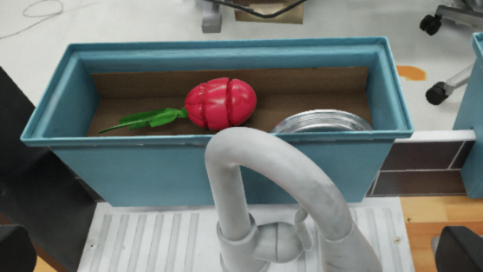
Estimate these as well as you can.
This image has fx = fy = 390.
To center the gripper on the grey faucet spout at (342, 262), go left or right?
That's right.
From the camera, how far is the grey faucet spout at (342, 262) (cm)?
Depth: 21.1cm.
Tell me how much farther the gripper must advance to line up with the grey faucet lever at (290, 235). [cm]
About 18.9cm along the axis.
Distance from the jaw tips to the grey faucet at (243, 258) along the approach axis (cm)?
Looks like 18.0cm.
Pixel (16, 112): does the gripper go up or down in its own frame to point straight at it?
In the gripper's frame, pointing straight at pixel (16, 112) requires the gripper to move down.
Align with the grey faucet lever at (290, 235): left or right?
Should be right.
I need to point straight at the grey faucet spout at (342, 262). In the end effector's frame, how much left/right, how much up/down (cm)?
Shift 4.4cm to the right and 9.9cm down.
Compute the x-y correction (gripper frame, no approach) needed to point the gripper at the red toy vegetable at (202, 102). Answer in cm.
It's 4.9cm to the left and 6.0cm down in the gripper's frame.
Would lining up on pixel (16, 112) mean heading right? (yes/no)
no
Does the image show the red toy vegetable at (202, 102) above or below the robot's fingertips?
The red toy vegetable at (202, 102) appears above the robot's fingertips in the image.
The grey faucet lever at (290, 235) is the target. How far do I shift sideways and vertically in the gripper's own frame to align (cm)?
Move 2.0cm to the right and 17.1cm down.
